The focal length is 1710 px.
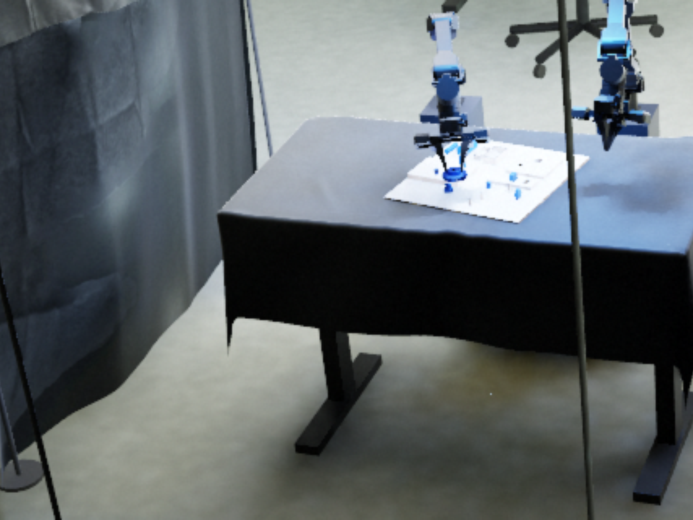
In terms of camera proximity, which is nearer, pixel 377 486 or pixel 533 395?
pixel 377 486

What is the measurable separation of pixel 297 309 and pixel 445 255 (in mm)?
455

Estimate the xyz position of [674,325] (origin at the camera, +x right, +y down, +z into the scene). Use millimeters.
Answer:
(762, 153, 3974)

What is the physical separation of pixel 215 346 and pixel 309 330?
292 mm

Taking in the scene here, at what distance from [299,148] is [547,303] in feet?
3.013

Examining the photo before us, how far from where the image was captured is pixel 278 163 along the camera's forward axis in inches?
179.58

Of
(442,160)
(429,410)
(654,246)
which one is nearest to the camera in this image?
(654,246)

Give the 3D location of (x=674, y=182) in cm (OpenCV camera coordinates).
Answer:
(80.6, -18.9, 420.0)

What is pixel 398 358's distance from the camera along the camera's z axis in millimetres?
5049

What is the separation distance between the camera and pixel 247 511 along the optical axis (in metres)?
4.472

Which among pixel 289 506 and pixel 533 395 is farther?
pixel 533 395

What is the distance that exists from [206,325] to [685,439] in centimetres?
159.4

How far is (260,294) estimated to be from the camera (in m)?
4.396

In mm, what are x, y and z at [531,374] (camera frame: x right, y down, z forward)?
(529, 327, 4889)

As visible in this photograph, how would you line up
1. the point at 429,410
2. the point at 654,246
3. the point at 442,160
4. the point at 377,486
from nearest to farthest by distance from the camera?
the point at 654,246
the point at 442,160
the point at 377,486
the point at 429,410

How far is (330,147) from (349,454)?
0.833 metres

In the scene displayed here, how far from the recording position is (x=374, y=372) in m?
4.977

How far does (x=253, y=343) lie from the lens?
5219 millimetres

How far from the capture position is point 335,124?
474.8 cm

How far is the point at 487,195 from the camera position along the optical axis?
424.0 cm

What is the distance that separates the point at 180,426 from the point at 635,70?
5.281 ft

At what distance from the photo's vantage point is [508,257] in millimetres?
4060

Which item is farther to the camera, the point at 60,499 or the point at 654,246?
the point at 60,499
